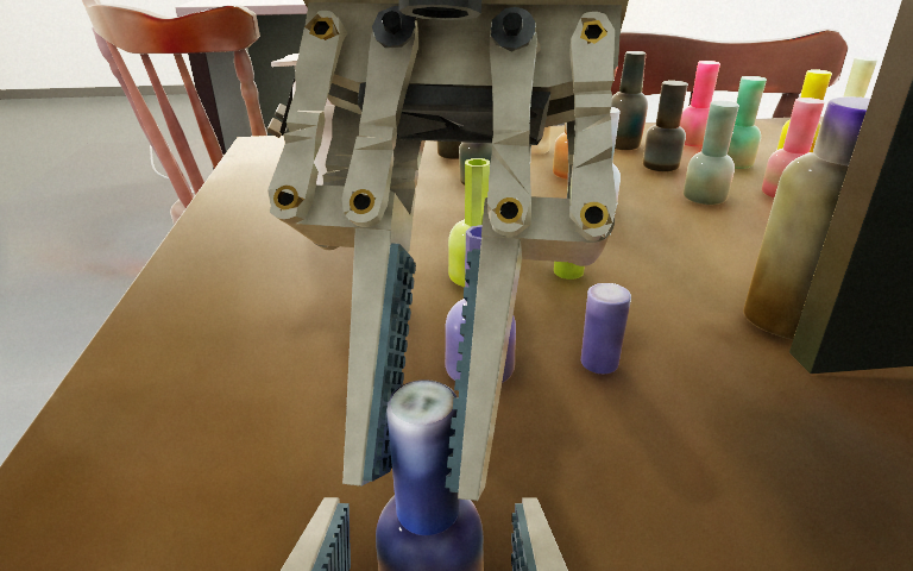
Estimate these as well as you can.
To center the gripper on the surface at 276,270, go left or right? left
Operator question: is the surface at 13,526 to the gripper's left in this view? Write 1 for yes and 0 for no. 1
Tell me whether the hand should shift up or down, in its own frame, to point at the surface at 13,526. down
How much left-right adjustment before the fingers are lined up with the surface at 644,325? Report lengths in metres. 0.099 m right
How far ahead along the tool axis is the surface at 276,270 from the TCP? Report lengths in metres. 0.181 m
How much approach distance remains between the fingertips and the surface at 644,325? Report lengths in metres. 0.129 m
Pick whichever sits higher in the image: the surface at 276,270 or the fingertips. the surface at 276,270
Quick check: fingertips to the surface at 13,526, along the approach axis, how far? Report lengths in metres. 0.024 m
